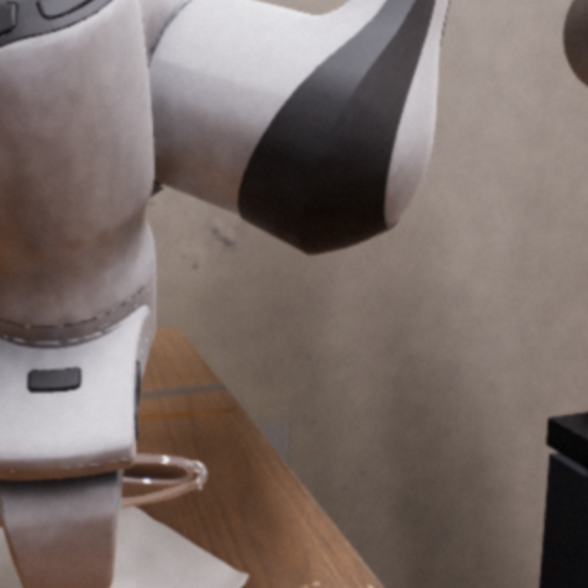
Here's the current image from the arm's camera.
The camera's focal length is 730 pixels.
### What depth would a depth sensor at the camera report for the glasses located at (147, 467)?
About 451 millimetres.

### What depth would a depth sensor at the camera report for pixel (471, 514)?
About 1219 millimetres.

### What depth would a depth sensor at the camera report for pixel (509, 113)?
About 1083 millimetres.

